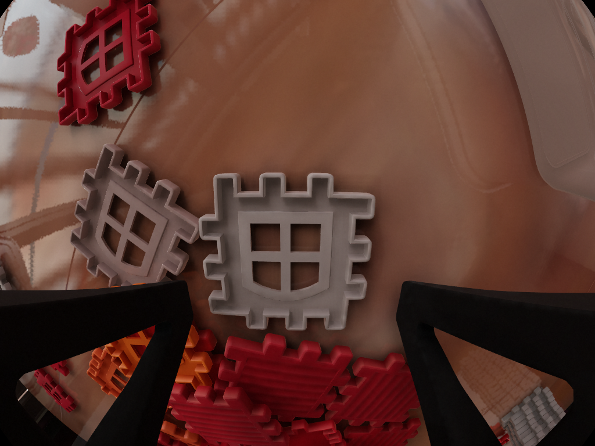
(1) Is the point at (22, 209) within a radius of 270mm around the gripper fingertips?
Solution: Yes.
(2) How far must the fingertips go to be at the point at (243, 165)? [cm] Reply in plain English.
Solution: The gap from the gripper tips to the point at (243, 165) is around 4.5cm.
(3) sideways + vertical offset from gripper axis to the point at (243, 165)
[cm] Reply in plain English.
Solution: Aligning the claw with the point at (243, 165) in the end effector's frame takes 1.6cm left and 4.0cm up.
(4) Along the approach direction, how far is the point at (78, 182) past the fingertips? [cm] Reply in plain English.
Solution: The approach depth from the fingertips to the point at (78, 182) is about 1.3cm.
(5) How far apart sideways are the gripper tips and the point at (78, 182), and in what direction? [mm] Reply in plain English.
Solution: Compared with the fingertips, the point at (78, 182) sits off to the side by 91mm left.
